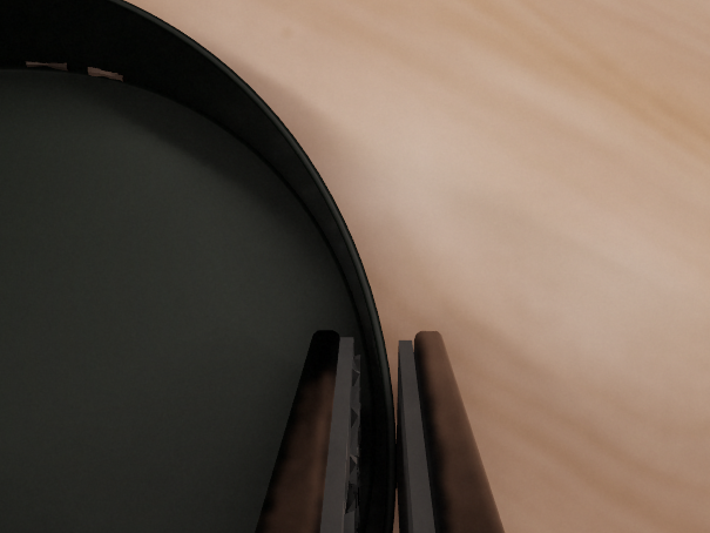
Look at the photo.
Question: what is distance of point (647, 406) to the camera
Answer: 10.5 centimetres.

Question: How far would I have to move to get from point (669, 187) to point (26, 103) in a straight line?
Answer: 13.7 centimetres.

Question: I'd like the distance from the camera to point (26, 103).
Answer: 11.6 centimetres.

